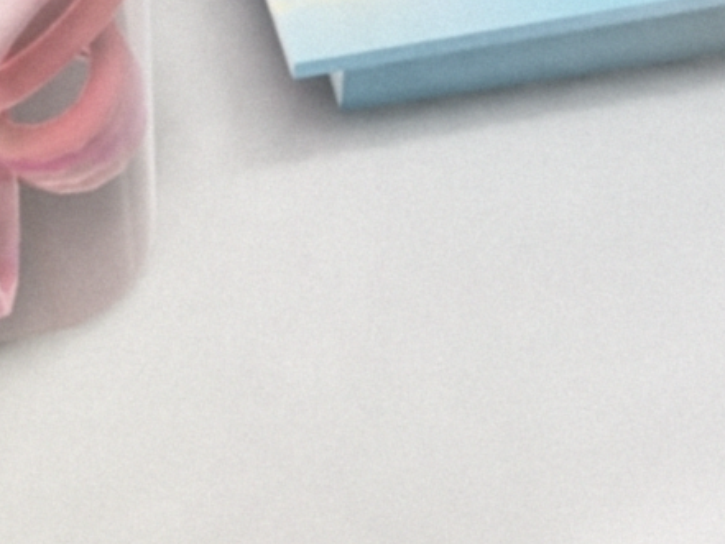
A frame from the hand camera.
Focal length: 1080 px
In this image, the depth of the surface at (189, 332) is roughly 21.7 centimetres.
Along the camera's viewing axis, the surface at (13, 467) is 20.2 centimetres out.
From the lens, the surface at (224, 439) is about 20.8 centimetres away.
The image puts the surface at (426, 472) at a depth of 20.7 centimetres.
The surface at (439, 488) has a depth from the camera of 20.6 centimetres.
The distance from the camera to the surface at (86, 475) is 20.3 centimetres.
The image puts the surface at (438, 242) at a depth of 23.1 centimetres.
